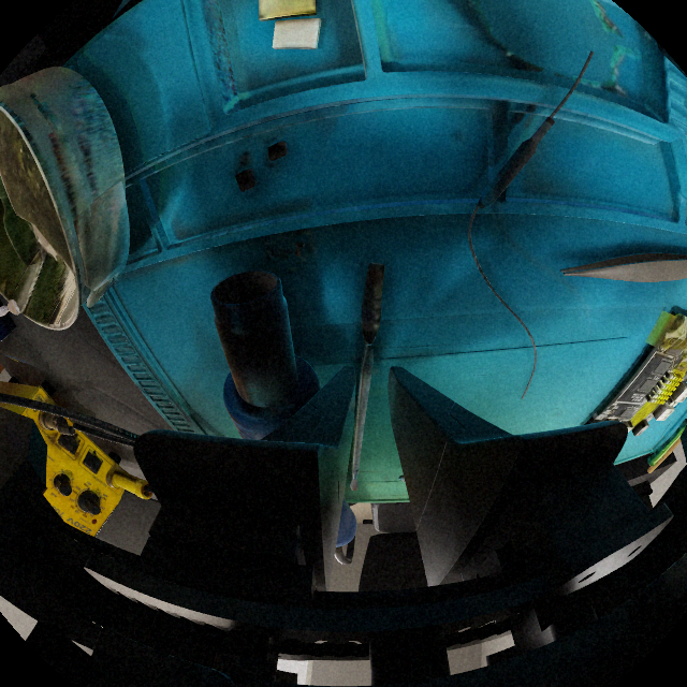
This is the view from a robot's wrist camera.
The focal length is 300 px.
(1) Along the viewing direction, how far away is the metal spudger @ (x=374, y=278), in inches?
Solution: ~3.5 inches.
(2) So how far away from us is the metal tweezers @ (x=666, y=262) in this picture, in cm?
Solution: ~6.2 centimetres.
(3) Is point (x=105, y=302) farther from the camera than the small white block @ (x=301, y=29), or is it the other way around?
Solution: Point (x=105, y=302).
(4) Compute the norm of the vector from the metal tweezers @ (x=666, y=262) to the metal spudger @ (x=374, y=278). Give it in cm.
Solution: ~11.4 centimetres.
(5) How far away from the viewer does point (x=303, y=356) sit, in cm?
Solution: ~11.8 centimetres.
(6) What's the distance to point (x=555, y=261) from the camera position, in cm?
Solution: ~8.0 centimetres.
